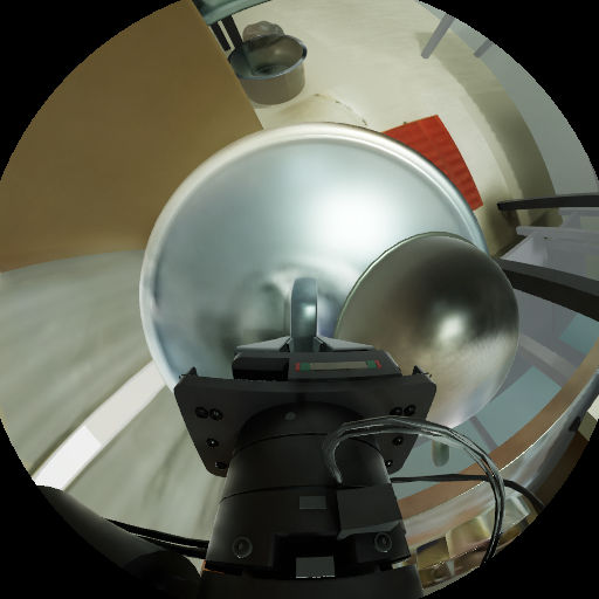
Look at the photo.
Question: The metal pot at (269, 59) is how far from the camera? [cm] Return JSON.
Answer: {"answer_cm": 58}

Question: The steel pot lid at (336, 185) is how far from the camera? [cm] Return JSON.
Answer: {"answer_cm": 16}

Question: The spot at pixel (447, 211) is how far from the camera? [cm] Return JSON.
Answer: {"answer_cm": 16}

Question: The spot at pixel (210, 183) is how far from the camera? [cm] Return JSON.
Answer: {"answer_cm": 17}

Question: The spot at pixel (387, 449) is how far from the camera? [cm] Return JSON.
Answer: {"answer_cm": 8}

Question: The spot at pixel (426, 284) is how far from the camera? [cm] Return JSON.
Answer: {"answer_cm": 13}

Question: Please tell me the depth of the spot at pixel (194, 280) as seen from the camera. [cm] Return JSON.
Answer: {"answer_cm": 19}

